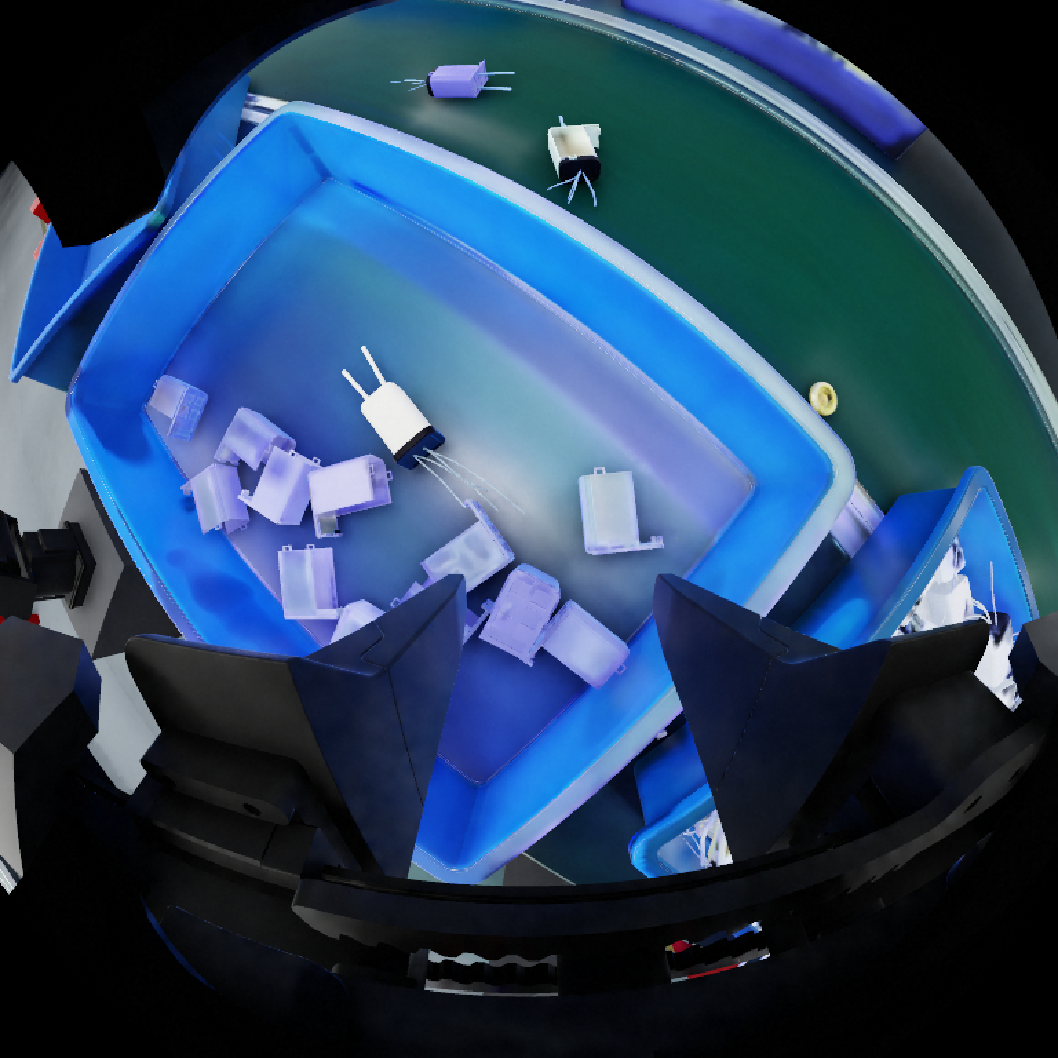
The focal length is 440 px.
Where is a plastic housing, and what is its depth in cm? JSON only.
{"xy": [517, 619], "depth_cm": 20.3}
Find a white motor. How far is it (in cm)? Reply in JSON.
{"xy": [401, 438], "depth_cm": 22.0}
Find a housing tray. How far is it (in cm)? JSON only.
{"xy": [312, 582], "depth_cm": 22.2}
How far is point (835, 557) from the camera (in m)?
0.23
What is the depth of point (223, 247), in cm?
23.0
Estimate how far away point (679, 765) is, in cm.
20.5
